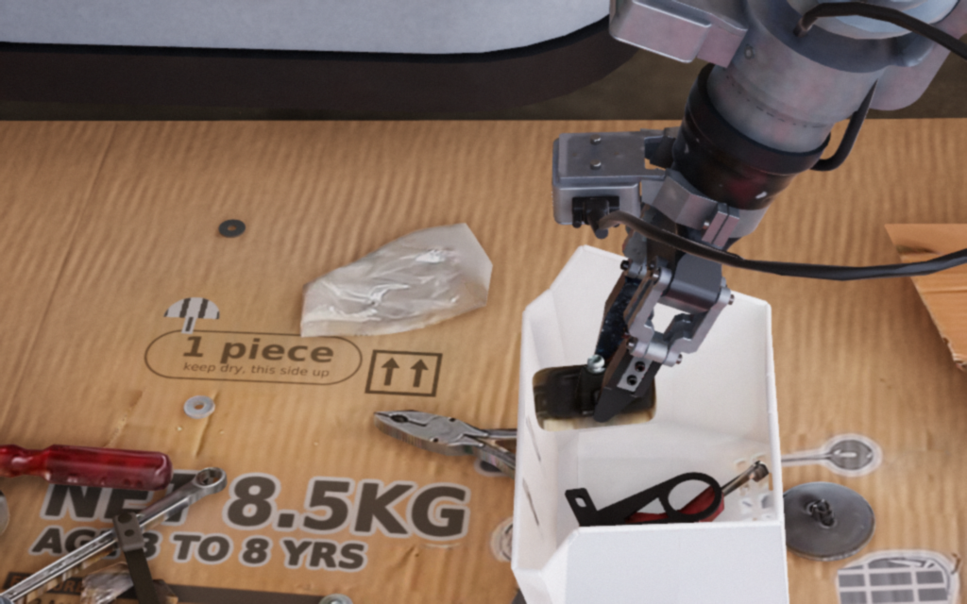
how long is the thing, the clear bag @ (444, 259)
The longest side of the clear bag @ (444, 259) is approximately 13 cm.
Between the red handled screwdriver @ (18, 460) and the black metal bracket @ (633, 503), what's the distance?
The direct distance between the red handled screwdriver @ (18, 460) and the black metal bracket @ (633, 503) works out to 36 cm.
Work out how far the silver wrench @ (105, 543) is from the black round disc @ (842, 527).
A string stretched from the silver wrench @ (105, 543) to the black round disc @ (842, 527) would measure 42 cm.
